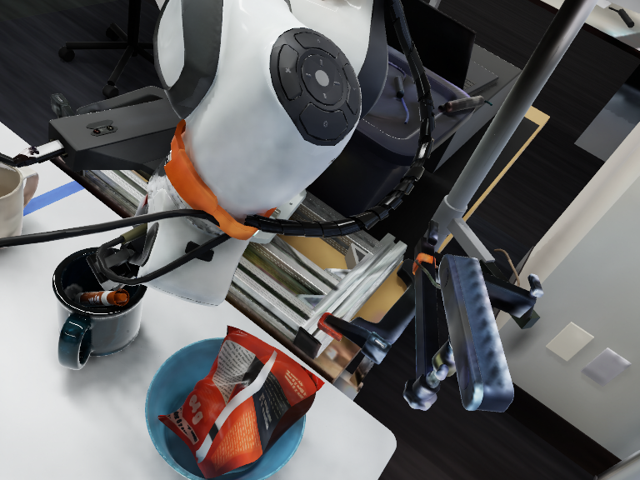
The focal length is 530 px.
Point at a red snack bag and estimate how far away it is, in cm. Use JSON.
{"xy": [260, 411], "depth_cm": 58.0}
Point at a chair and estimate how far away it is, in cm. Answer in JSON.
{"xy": [109, 87], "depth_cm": 223.7}
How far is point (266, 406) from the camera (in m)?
0.585
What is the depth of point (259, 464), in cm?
61.5
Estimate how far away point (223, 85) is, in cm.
32.9
